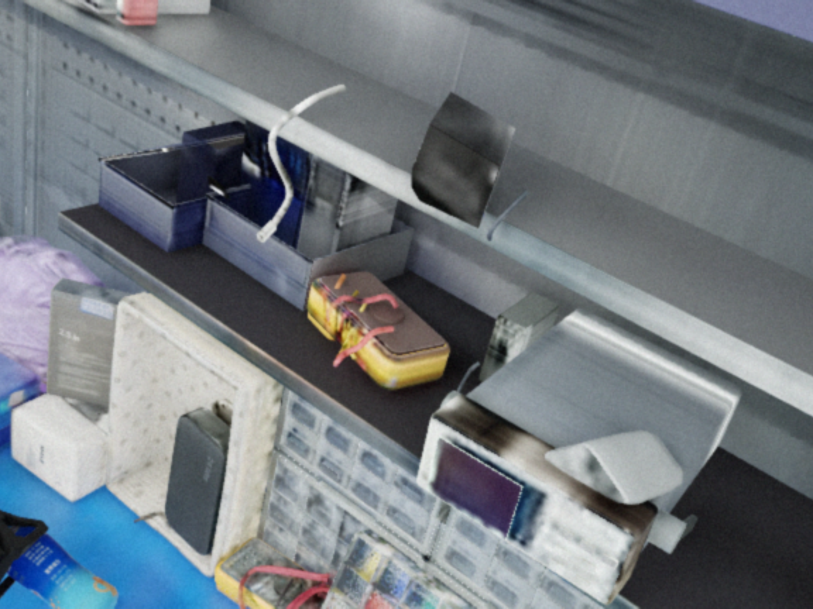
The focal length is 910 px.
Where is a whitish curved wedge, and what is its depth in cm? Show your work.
Position in the image: (620, 463)
Edge pixels: (606, 436), (623, 503)
Size in the image = √((623 - 606)² + (503 - 436)²) = 69 px
Physical size ≈ 5.9 cm
Distance from the camera = focal length × physical size / size in the image = 910 × 5.9 / 69 = 77.8 cm
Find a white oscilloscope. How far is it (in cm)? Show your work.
Position in the image: (479, 477)
Edge pixels: (488, 378), (678, 499)
Size in the image = √((678 - 488)² + (499 - 378)²) = 225 px
Physical size ≈ 20.8 cm
Distance from the camera = focal length × physical size / size in the image = 910 × 20.8 / 225 = 84.1 cm
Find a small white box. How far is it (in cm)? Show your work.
Position in the image: (54, 444)
Edge pixels: (11, 409), (105, 480)
Size in the image = √((105 - 11)² + (480 - 409)²) = 118 px
Physical size ≈ 17.5 cm
Distance from the camera = focal length × physical size / size in the image = 910 × 17.5 / 118 = 135.0 cm
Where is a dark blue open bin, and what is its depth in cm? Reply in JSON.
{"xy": [151, 183], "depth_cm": 126.0}
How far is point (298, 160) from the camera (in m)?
1.125
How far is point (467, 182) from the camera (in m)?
0.871
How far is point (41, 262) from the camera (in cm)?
142.9
